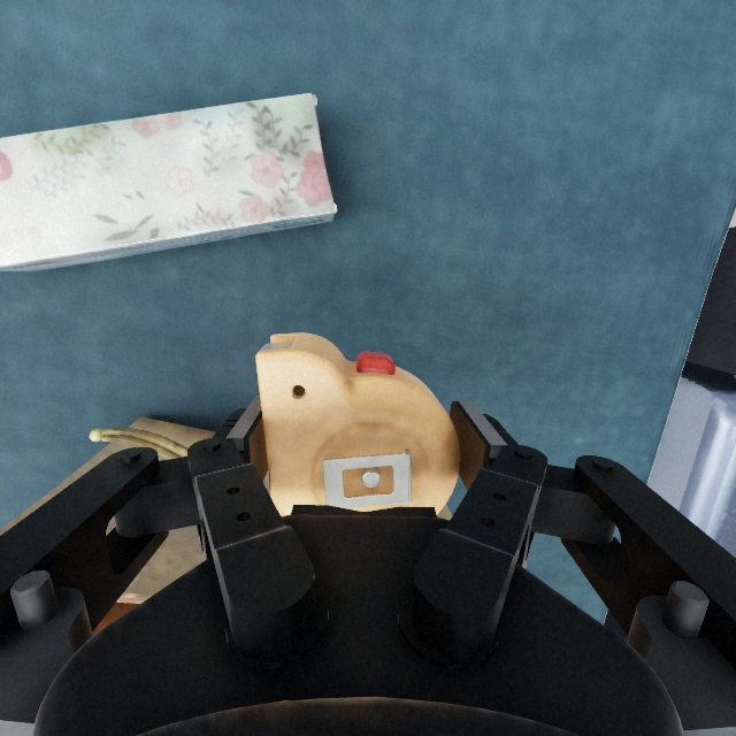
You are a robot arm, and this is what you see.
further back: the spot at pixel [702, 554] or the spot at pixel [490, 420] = the spot at pixel [490, 420]
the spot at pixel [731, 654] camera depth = 0.06 m
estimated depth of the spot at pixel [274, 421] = 0.12 m
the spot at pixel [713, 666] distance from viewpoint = 0.06 m
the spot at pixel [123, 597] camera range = 0.15 m
